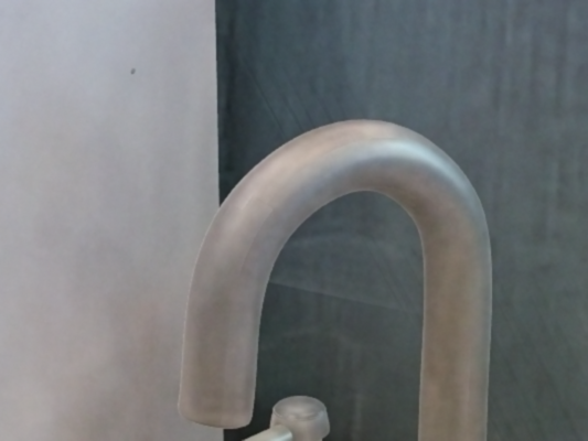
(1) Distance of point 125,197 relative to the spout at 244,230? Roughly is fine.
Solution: 5 inches.
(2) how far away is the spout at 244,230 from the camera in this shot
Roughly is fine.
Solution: 22 inches.
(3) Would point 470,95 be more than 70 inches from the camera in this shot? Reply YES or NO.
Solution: NO.
